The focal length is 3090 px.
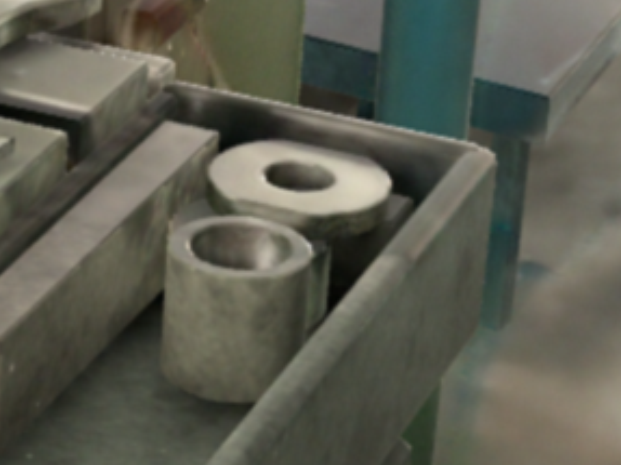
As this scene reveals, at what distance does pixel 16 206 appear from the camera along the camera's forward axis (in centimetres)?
72.5

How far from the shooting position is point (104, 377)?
0.731m

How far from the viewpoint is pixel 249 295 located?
710 mm

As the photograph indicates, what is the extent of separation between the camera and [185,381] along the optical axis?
0.724 metres

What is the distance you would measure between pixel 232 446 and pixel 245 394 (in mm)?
87

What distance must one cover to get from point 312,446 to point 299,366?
18 millimetres

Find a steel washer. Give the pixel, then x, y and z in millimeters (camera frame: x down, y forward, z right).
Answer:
(245, 171), at (-15, 774, -16)

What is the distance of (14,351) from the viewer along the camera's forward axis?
68.6 centimetres

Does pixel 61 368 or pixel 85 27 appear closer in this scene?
pixel 61 368

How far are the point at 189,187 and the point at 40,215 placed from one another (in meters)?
0.056

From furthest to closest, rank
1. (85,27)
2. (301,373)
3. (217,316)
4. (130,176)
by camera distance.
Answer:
(85,27) → (130,176) → (217,316) → (301,373)

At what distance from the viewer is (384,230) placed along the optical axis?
0.771 meters

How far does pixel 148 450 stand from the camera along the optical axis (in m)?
0.701

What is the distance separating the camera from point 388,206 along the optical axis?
2.533 feet

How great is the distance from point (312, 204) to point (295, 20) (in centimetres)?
68.9

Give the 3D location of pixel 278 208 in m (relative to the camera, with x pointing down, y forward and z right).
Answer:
(-0.006, 0.756, -0.008)

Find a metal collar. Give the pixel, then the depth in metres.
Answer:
(210,338), 0.716 metres

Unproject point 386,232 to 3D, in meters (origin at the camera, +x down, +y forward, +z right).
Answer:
(0.000, 0.771, 0.019)

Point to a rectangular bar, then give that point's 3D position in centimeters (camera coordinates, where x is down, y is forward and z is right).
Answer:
[7, 377], at (3.2, 68.6, -6.7)
